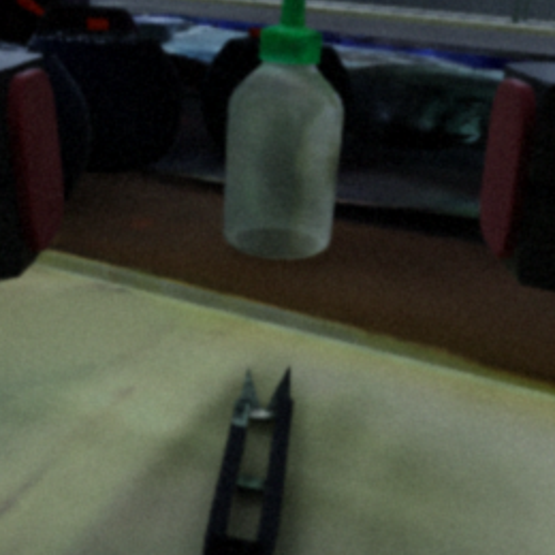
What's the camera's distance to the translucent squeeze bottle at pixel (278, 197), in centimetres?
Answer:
Looking through the camera, the translucent squeeze bottle at pixel (278, 197) is about 38.6 cm away.
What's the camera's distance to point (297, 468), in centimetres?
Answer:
Looking through the camera, point (297, 468) is about 25.2 cm away.
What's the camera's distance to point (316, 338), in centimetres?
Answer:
Looking through the camera, point (316, 338) is about 34.6 cm away.
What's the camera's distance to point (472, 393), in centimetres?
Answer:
Looking through the camera, point (472, 393) is about 30.8 cm away.
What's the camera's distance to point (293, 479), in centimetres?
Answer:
Looking through the camera, point (293, 479) is about 24.7 cm away.
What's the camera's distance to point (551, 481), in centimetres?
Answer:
Looking through the camera, point (551, 481) is about 25.5 cm away.
